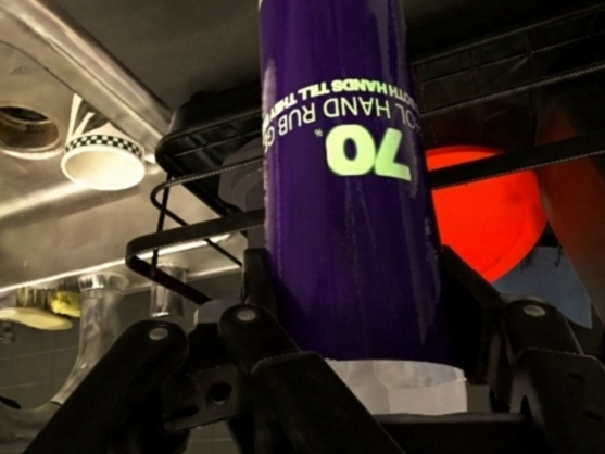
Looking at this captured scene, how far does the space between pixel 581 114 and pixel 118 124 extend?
0.287m

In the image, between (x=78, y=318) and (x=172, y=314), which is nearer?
(x=172, y=314)

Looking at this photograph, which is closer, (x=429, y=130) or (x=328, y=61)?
(x=328, y=61)

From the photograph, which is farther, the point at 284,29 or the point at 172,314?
the point at 172,314

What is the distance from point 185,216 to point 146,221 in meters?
0.057

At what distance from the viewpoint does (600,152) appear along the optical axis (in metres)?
0.242

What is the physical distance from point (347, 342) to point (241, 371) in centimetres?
2.9

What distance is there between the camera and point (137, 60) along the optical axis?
0.338 meters

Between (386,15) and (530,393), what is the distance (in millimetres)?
114

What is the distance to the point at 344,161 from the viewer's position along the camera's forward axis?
14.4 centimetres

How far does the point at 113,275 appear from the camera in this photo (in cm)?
67.6

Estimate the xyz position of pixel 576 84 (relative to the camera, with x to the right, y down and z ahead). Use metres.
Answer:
(0.129, -0.069, 0.292)

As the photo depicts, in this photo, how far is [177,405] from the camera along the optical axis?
111 millimetres

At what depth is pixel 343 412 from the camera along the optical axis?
85 mm

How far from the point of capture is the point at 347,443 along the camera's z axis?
79 mm

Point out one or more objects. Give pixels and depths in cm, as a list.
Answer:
- black dish rack (491, 169): 25.3 cm
- dish brush (16, 312): 68.4 cm

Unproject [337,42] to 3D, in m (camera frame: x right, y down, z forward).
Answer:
(0.009, -0.052, 0.159)

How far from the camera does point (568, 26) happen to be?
330 millimetres
